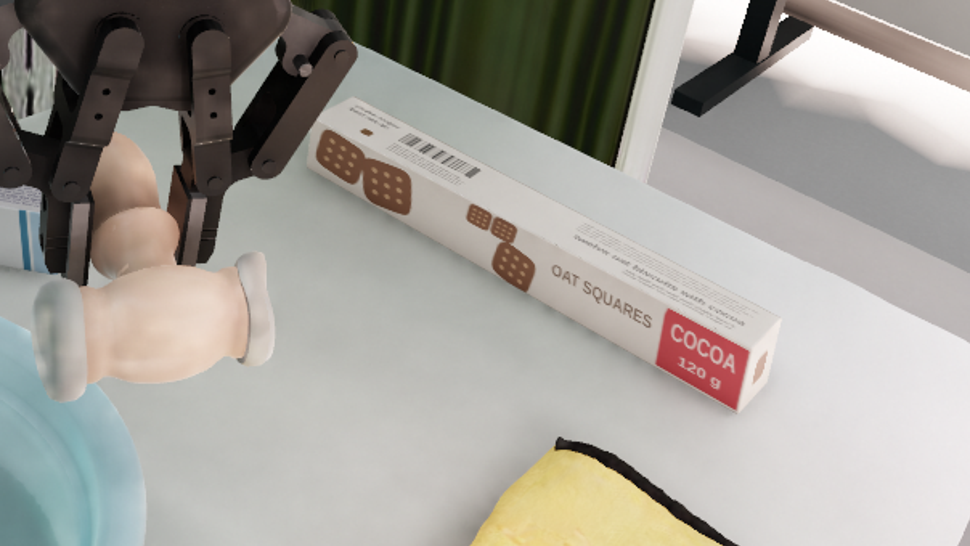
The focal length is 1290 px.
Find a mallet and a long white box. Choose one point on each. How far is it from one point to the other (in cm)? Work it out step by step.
Mallet: at (127, 342), depth ~ 39.9 cm
Long white box: at (598, 260), depth ~ 71.6 cm
Gap across the image ~ 14.2 cm
Depth gap = 71.6 - 39.9 = 31.7 cm
Distance = sqrt(gap across the image**2 + depth gap**2) = sqrt(14.2**2 + 31.7**2) = 34.7 cm
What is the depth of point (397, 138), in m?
0.780
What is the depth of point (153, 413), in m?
0.604
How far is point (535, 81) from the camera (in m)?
1.302
